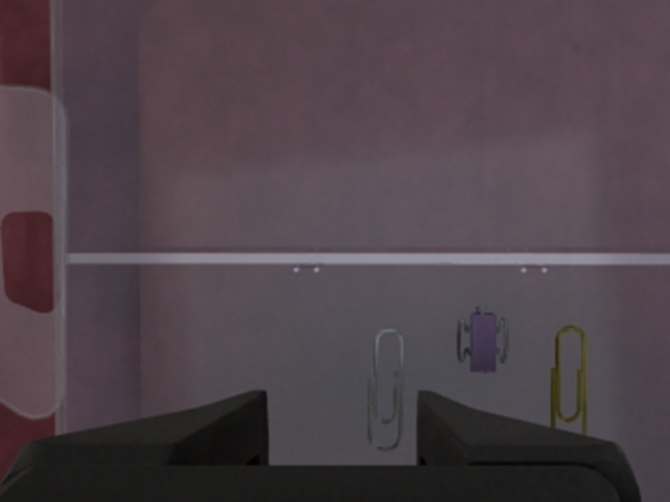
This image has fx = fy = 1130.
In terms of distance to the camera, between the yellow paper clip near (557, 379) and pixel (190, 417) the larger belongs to the yellow paper clip near (557, 379).
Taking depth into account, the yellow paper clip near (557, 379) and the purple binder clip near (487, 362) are 1.8 cm apart.
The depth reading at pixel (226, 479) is 12.7 cm.
